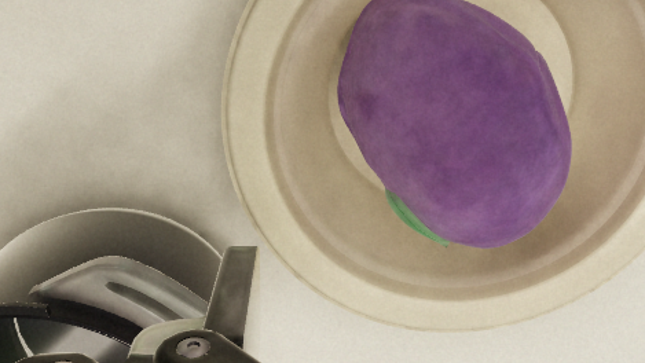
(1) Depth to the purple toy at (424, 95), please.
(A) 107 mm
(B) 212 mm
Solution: B
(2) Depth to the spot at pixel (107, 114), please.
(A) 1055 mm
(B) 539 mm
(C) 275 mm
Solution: C
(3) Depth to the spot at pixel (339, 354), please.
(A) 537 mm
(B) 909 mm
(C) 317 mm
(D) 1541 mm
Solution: C
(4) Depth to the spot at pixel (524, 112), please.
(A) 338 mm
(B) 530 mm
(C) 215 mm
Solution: C
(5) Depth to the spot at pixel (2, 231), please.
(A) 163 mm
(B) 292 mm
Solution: B
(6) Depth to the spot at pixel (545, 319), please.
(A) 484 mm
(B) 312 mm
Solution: B
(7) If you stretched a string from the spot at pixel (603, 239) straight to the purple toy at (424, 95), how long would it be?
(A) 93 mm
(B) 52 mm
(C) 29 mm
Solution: A
